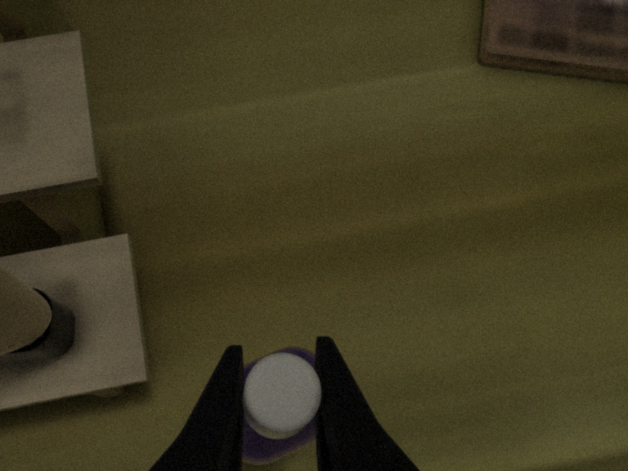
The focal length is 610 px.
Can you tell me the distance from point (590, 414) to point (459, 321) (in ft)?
0.189

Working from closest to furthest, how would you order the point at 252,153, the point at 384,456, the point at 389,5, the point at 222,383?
1. the point at 384,456
2. the point at 222,383
3. the point at 252,153
4. the point at 389,5

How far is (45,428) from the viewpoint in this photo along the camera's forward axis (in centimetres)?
22.2

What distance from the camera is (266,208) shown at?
25.2cm

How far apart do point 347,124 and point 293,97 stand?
0.088 ft

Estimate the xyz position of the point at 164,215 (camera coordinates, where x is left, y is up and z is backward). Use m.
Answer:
(0.061, 0.008, -0.249)

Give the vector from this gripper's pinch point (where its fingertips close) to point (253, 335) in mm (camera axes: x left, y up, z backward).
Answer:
(16, -11, -98)

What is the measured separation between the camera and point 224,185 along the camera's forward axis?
25.4 cm

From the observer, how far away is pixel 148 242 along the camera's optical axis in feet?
0.804

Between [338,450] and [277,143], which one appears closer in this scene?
[338,450]

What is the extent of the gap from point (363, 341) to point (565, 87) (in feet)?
0.476

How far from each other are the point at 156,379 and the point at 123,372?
4.1 cm

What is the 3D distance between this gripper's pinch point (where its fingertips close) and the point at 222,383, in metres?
0.023

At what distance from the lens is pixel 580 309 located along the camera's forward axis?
0.247m

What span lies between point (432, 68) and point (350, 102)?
41 millimetres

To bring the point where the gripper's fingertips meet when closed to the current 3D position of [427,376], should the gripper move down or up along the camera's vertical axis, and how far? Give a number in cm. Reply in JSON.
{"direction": "down", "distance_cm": 2.6}

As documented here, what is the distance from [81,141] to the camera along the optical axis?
0.171 m

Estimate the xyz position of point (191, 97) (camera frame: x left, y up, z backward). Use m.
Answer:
(0.053, 0.060, -0.265)

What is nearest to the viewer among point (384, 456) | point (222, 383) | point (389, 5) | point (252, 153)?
point (384, 456)

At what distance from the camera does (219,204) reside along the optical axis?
0.825 ft

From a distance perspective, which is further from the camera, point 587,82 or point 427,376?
point 587,82

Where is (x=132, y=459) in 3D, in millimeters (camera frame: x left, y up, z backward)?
(66, -82, -221)

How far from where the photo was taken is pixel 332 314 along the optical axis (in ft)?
0.790

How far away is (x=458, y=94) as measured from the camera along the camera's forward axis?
273 mm

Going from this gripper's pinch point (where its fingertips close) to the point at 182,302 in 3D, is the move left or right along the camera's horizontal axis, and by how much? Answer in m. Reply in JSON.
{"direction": "left", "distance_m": 0.044}

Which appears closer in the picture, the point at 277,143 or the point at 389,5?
the point at 277,143

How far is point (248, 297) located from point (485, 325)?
0.093 metres
